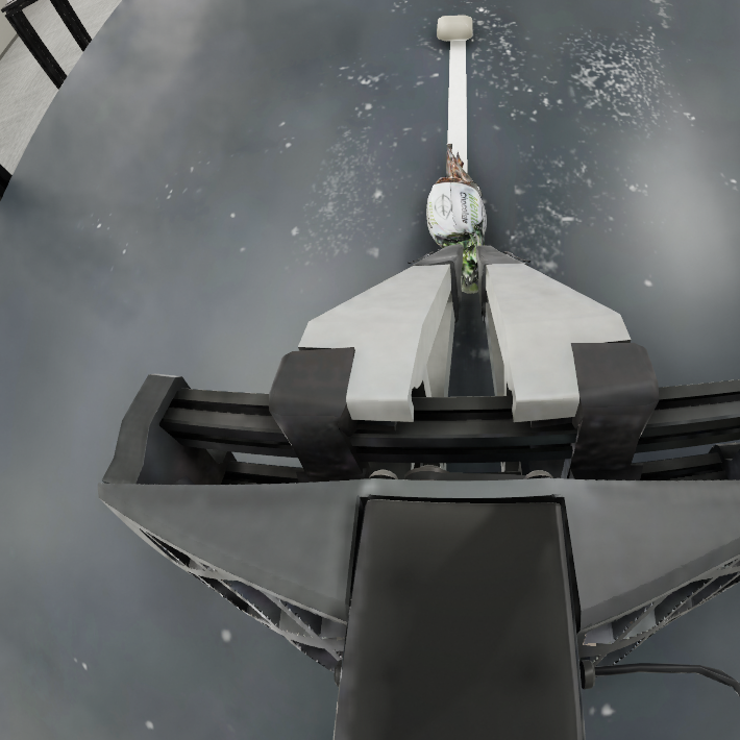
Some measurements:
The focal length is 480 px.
Depth estimate for the point at (585, 438), please.
A: 3.9 cm B: 16.8 cm C: 8.1 cm D: 1.8 cm
C
How far does the camera sit from the candy at pixel (457, 199)?
A: 10.7 cm B: 4.9 cm C: 15.9 cm D: 7.2 cm
C
what depth is the point at (683, 166) at
A: 11.1 cm B: 16.5 cm
B
